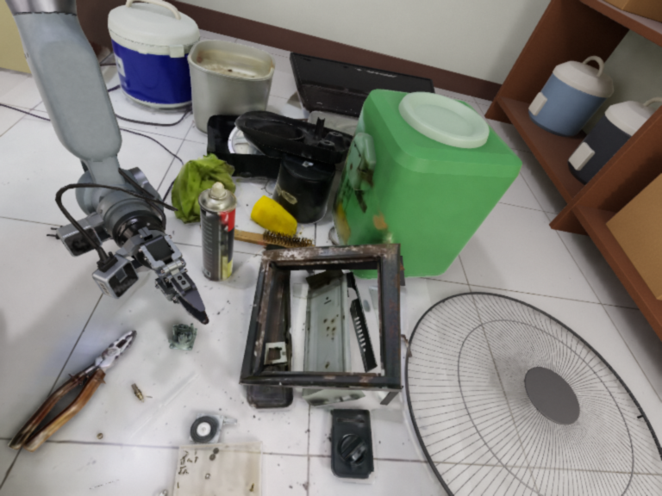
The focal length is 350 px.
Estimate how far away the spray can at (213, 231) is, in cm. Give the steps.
Real span: about 6.1 cm
Edge pixels: (201, 231), (234, 231)
Apparent span = 234 - 201 = 33 px
Distance = focal length * real span / apparent span = 350 * 6.1 / 33 = 64.7 cm
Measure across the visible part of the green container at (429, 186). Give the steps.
Real span: about 31.6 cm
Edge pixels: (349, 150), (488, 214)
Apparent span = sqrt((488 - 349)^2 + (214 - 150)^2) = 153 px
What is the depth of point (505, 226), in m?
1.138
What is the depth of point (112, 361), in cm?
59.2
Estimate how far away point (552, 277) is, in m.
1.019
